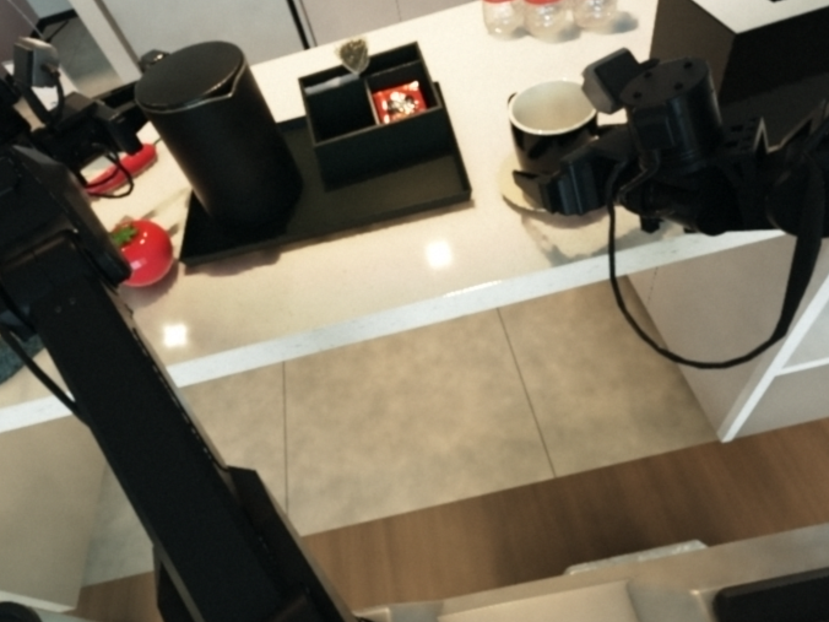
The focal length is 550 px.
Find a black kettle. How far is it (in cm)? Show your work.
Location: (222, 160)
Edge pixels: (171, 155), (269, 108)
Size in pixels = √((269 - 171)² + (155 - 108)²) = 109 px
Physical size ≈ 11.9 cm
Depth = focal length × physical size / size in pixels = 550 × 11.9 / 109 = 60.0 cm
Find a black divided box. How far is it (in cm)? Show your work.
Location: (351, 152)
Edge pixels: (309, 131), (436, 91)
Size in pixels = √((436 - 309)² + (131 - 91)²) = 133 px
Physical size ≈ 16.4 cm
Depth = focal length × physical size / size in pixels = 550 × 16.4 / 133 = 67.8 cm
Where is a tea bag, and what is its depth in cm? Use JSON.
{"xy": [357, 63], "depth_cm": 66.1}
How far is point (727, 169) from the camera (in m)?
0.381
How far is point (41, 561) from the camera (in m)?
1.159
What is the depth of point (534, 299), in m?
1.468
